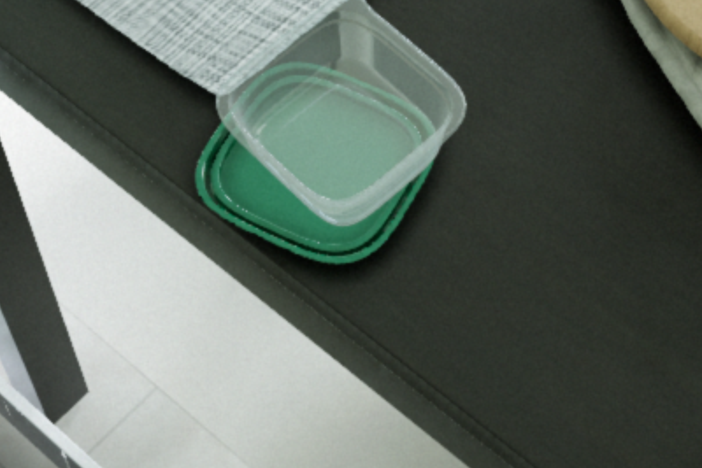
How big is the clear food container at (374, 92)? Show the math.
True span ~ 8.6 cm
Edges: (275, 40), (414, 178)
Span in the image = sqrt((414 - 275)**2 + (178 - 40)**2) = 196 px
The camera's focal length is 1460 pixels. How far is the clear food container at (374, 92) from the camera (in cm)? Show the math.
Distance = focal length * true span / span in the image = 1460 * 8.6 / 196 = 64.1 cm
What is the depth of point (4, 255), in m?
1.138
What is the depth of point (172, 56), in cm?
68.3
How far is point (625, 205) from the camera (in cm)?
64.6
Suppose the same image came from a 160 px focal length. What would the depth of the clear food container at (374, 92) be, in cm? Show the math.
Distance = focal length * true span / span in the image = 160 * 8.6 / 196 = 7.0 cm
